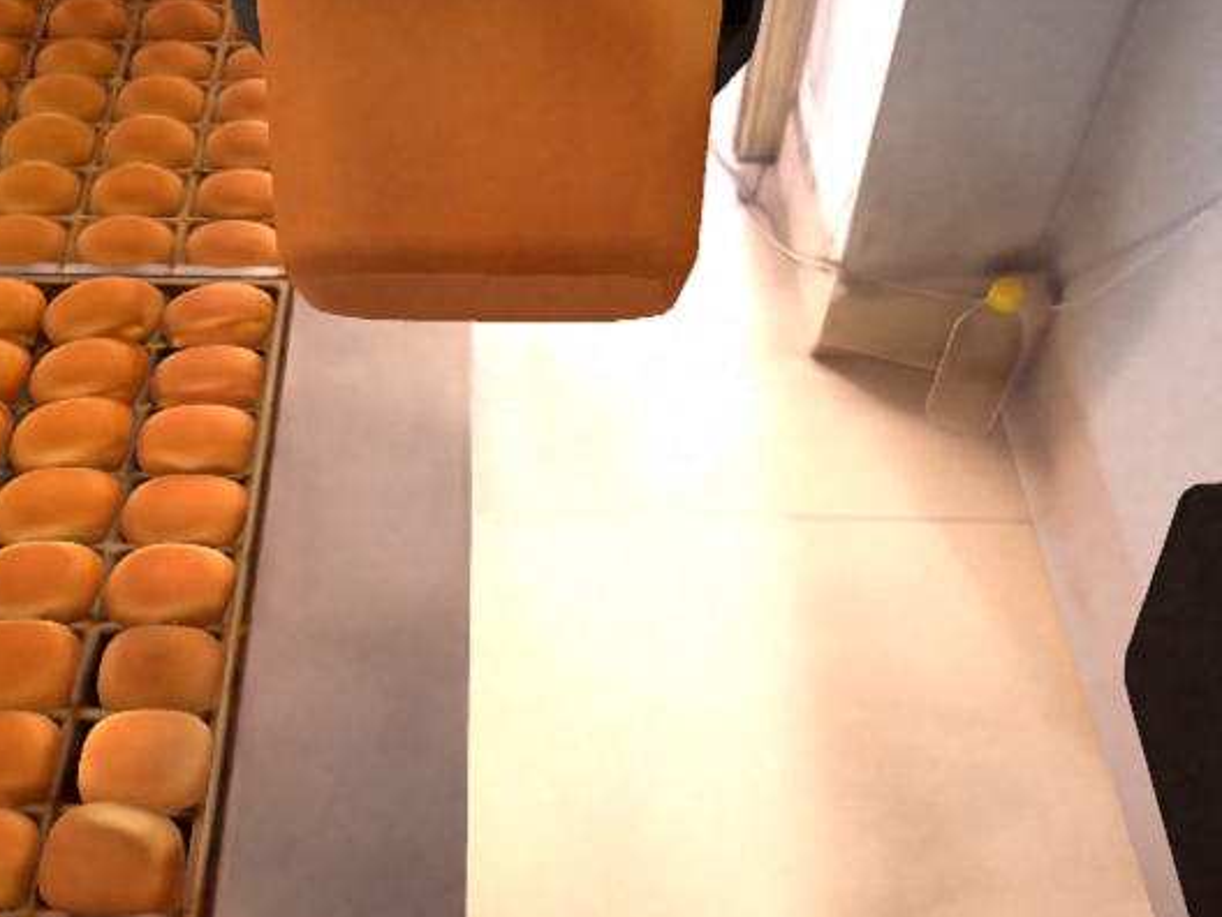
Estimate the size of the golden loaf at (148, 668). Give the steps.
Physical size ≈ 5.6 cm
Endpoints: (99, 667), (222, 671)
Size in the image = sqrt((222 - 99)^2 + (671 - 667)^2) = 123 px
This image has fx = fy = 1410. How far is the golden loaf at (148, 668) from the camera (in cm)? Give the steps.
Depth = focal length * physical size / size in the image = 1410 * 5.6 / 123 = 64.2 cm
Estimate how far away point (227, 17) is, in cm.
102.4
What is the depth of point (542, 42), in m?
0.156
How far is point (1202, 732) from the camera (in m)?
0.075
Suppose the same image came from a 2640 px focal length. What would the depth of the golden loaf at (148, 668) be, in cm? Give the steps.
Depth = focal length * physical size / size in the image = 2640 * 5.6 / 123 = 120.2 cm
